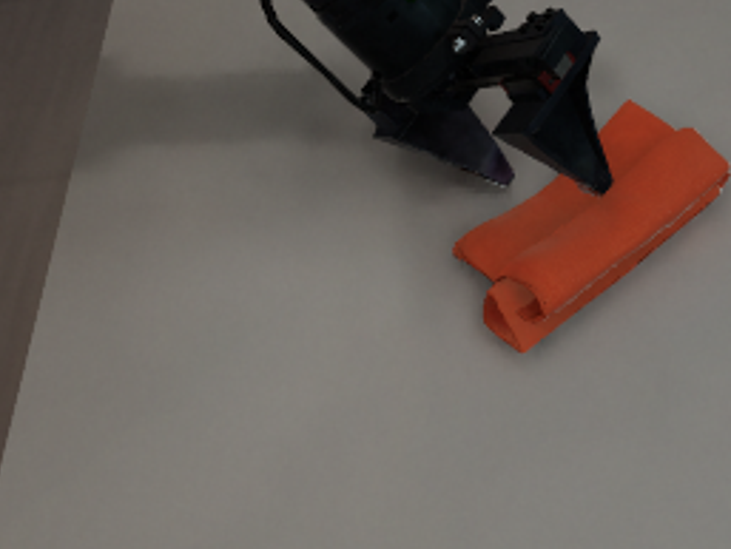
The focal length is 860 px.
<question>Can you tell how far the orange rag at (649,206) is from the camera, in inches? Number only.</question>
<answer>17.7</answer>
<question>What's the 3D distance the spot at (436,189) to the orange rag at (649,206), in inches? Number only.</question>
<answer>5.3</answer>
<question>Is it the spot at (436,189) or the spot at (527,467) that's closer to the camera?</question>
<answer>spot at (527,467)</answer>
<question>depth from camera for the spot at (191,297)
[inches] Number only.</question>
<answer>20.1</answer>
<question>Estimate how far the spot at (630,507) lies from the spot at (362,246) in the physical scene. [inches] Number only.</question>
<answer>8.5</answer>
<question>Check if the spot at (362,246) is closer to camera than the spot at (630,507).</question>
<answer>No.</answer>
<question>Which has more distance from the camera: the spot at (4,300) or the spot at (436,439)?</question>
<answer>spot at (4,300)</answer>
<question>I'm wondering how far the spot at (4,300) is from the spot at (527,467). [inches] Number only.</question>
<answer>52.4</answer>
